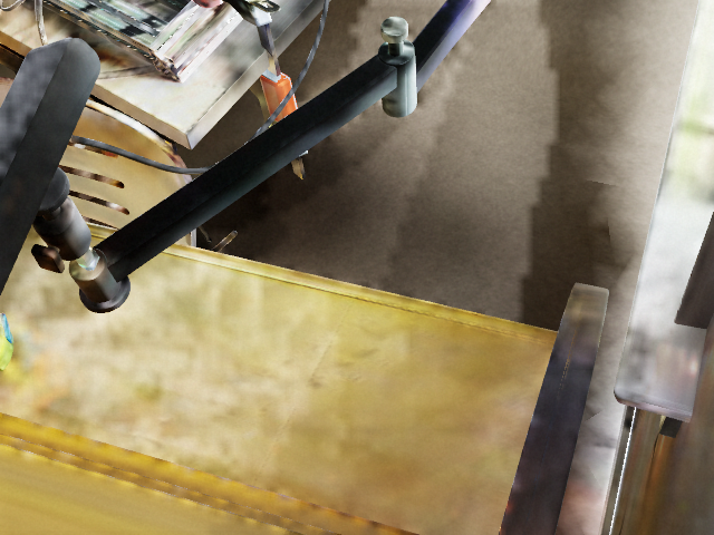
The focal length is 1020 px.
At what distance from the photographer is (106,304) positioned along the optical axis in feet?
2.09

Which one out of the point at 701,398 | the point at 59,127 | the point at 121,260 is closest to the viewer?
the point at 59,127

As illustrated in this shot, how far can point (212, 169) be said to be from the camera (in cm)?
64.9

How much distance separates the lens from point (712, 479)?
0.58 meters

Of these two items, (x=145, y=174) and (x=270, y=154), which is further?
(x=145, y=174)

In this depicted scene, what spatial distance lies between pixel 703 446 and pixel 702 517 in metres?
0.08

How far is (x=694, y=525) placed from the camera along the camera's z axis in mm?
608

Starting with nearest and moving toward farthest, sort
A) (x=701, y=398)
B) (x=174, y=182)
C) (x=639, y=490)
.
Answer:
1. (x=701, y=398)
2. (x=174, y=182)
3. (x=639, y=490)

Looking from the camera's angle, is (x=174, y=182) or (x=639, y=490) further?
(x=639, y=490)

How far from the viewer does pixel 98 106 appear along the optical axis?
100.1 centimetres

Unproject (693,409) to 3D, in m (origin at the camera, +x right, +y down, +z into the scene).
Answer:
(0.250, 0.106, 0.758)

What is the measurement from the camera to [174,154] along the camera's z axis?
97.1cm

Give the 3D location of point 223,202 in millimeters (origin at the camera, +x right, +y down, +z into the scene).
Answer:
(-86, -42, 655)

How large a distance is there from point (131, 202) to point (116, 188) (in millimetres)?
20

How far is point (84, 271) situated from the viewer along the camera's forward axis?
612mm

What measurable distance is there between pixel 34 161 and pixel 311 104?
8.18 inches

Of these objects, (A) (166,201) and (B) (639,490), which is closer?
(A) (166,201)

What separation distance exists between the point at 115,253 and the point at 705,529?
37.6 centimetres

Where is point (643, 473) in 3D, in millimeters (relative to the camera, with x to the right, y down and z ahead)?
(312, 225, 1111)

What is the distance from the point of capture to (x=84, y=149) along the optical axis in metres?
1.05

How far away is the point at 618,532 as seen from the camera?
1297mm

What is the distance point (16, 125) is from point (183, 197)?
13.1cm

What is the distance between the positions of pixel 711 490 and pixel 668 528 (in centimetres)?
18.1
